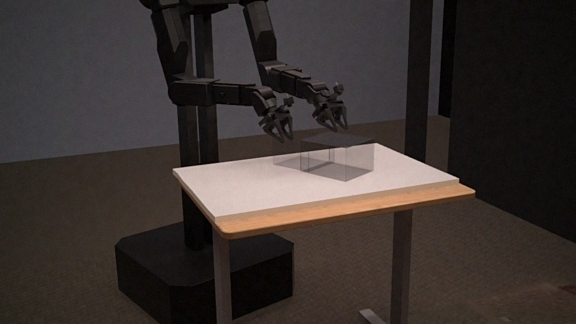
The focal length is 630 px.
**Question:** What distance separates the clear plastic case at (326, 162) from the camera (m)?
**Answer:** 1.99

**Question:** Report the depth value at point (286, 71). Answer in m.
**Answer:** 2.27

**Question:** depth check: point (172, 94) vs point (202, 225), which is farther
**Answer:** point (202, 225)

**Question:** If I'm looking through this camera, how far away is point (187, 156) (m)?
**Answer:** 2.54

